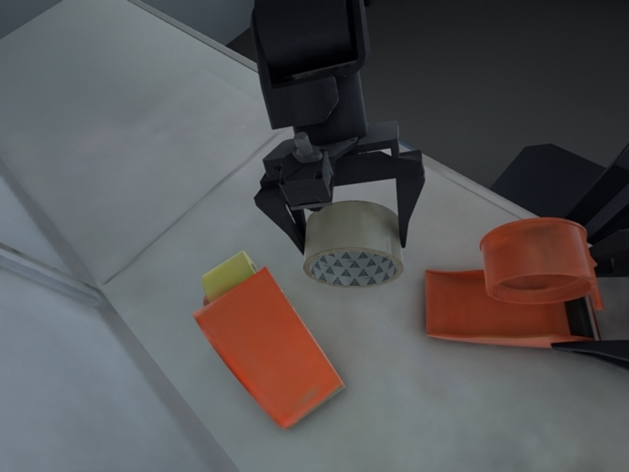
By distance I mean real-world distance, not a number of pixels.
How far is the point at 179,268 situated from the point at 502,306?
1.233 ft

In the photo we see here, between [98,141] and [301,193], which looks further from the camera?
[98,141]

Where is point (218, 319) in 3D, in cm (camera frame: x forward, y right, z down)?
(28.2, -7.6, 6.6)

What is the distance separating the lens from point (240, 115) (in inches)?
22.35

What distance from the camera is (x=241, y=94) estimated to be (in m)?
0.591

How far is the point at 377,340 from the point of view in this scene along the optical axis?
14.72 inches

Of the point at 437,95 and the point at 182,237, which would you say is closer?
the point at 182,237

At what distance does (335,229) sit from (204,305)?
14.0 centimetres

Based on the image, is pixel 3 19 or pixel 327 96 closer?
pixel 327 96

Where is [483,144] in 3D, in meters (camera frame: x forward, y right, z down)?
(1.615, 0.764, -0.416)

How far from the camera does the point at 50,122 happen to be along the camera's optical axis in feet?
2.094

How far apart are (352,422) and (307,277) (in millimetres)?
158

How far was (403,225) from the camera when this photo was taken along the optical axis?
28.7cm

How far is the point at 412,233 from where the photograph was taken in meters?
0.425

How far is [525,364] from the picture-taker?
34.2 centimetres

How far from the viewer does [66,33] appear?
0.778 metres

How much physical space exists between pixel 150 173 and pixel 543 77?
6.376 feet
